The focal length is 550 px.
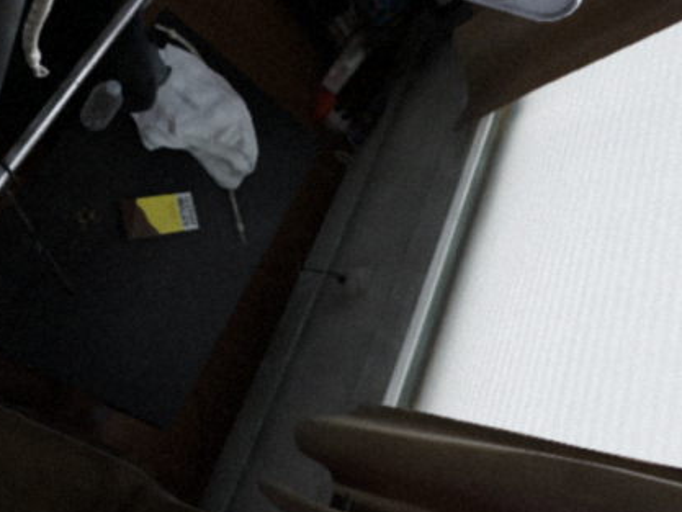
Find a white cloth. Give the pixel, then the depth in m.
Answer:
(198, 100), 1.335 m

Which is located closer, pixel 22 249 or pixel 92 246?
pixel 22 249

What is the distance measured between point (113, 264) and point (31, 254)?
167mm

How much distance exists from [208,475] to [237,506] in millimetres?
192

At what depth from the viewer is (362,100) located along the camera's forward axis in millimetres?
2282

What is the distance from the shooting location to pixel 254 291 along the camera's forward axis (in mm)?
1937

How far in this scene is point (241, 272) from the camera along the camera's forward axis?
4.638 ft

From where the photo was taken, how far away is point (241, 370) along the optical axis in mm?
1872

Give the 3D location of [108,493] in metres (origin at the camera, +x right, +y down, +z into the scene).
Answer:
(-0.507, 0.515, 1.162)

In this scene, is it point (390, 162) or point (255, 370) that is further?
point (390, 162)

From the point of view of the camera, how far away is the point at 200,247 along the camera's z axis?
1353 mm

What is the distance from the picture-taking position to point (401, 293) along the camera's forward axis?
1449mm

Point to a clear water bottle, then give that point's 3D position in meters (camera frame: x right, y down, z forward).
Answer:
(94, 107), at (-0.513, -0.308, 1.114)

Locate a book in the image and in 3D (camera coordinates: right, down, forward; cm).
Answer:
[167,216], at (-41.6, -9.4, 128.9)

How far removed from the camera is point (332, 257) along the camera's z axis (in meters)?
2.005

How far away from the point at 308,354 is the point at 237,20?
4.098 ft

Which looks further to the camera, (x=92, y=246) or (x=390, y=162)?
(x=390, y=162)

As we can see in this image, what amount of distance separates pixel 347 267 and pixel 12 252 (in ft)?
3.460

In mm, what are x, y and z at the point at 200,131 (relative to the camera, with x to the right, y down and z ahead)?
(-344, -302, 1318)

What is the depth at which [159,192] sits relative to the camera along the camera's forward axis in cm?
130.5
